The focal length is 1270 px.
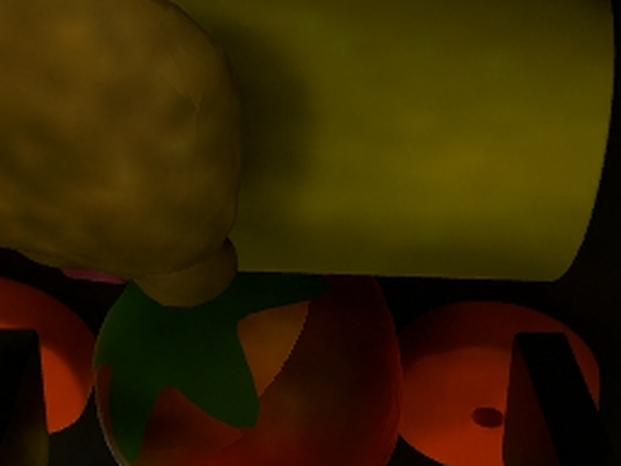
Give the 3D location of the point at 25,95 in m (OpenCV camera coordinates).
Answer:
(-0.023, -0.011, 0.103)

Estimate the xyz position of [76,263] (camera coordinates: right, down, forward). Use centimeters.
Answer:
(-2.2, 0.3, 12.0)

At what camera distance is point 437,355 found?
197 millimetres

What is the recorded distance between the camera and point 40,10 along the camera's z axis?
3.91 inches

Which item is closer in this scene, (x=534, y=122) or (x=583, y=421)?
(x=534, y=122)

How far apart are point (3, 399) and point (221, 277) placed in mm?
46

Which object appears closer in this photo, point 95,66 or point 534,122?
point 95,66

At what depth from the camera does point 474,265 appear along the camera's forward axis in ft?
0.47

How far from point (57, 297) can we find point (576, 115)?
0.395 feet

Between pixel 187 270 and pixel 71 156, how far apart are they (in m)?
0.02

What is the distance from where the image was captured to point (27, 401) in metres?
0.16

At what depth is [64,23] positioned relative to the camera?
0.325 feet

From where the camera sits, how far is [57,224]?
0.367ft

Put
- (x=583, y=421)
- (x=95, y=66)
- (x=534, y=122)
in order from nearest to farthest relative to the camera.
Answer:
(x=95, y=66), (x=534, y=122), (x=583, y=421)

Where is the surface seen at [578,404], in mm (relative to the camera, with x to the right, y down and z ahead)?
(32, 21, 154)

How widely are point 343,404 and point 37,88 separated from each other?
0.08 meters

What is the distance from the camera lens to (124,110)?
0.10m

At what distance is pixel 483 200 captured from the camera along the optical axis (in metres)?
0.13

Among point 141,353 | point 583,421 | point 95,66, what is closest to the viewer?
point 95,66

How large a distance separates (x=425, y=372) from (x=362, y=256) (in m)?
0.06

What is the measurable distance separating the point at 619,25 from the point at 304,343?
5.8cm

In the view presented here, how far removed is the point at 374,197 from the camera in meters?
0.13

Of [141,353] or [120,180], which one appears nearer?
[120,180]
